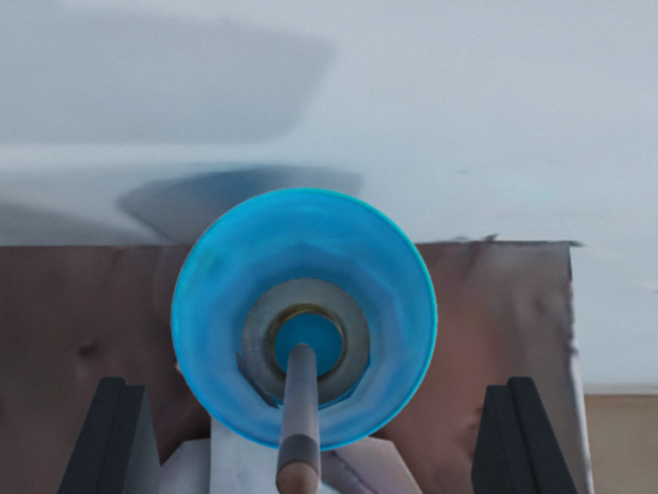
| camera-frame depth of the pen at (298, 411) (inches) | 8 |
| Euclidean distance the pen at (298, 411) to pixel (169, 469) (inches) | 5 |
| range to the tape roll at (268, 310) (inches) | 11 |
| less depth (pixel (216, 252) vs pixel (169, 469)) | pixel (216, 252) |
